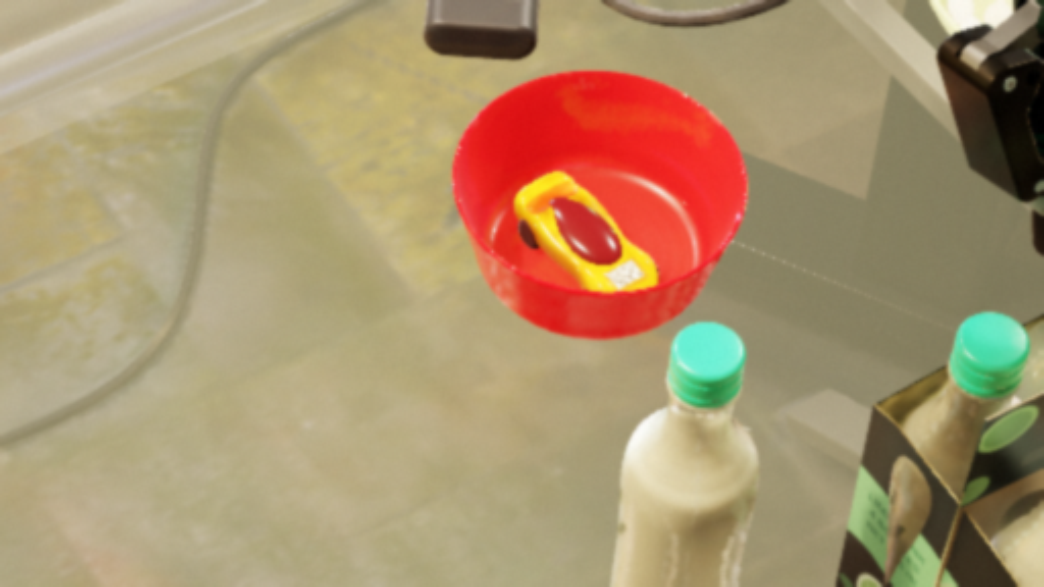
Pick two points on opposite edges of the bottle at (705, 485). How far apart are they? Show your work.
Physical size ≈ 4.9 cm
Edges: (619, 477), (758, 490)
Size in pixels = sqrt((758 - 619)^2 + (490 - 477)^2) = 140 px
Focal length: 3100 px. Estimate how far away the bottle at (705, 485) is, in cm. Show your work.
Distance from the camera = focal length * physical size / size in pixels = 3100 * 4.9 / 140 = 108.5 cm
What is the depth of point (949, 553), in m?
1.09
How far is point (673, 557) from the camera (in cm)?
110.1
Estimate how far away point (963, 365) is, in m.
1.05
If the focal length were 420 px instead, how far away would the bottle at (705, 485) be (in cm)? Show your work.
Distance from the camera = focal length * physical size / size in pixels = 420 * 4.9 / 140 = 14.7 cm
